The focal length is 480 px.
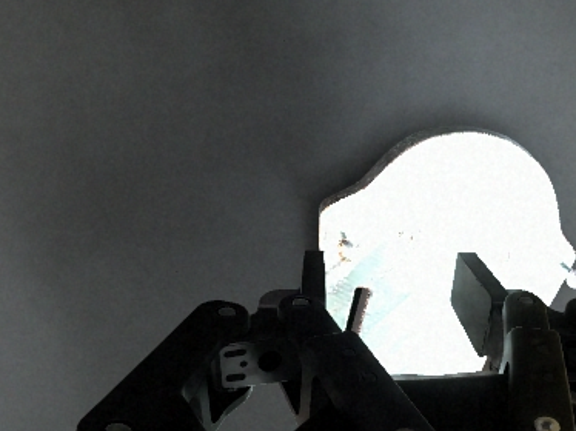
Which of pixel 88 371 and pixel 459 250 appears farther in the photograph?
pixel 88 371

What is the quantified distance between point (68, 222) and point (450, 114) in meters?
0.27

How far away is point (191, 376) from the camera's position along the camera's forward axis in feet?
0.31

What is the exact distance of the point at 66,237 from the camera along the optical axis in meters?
0.32

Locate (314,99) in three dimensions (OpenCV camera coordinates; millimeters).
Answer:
(17, -71, 285)

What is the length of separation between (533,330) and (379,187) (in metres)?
0.19

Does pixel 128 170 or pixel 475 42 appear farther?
pixel 128 170

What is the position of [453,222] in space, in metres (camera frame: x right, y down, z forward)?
(0.104, 0.005, 0.288)

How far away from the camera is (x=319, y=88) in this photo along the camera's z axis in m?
0.28

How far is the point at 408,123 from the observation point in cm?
28.9

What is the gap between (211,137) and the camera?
11.57 inches

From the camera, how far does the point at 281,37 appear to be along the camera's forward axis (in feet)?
0.90

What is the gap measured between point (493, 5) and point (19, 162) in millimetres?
339

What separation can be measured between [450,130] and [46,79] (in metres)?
0.27

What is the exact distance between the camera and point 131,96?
28.6cm

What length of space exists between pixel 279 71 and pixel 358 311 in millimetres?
170

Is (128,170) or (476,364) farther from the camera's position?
(476,364)

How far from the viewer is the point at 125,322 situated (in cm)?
34.0

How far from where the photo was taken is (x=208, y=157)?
298 millimetres

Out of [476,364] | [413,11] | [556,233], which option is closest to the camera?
[413,11]

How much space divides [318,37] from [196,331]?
0.22 m

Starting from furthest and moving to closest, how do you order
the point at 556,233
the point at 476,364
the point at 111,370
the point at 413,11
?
the point at 111,370
the point at 476,364
the point at 556,233
the point at 413,11

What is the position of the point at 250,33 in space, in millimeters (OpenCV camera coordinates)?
(-23, -110, 272)
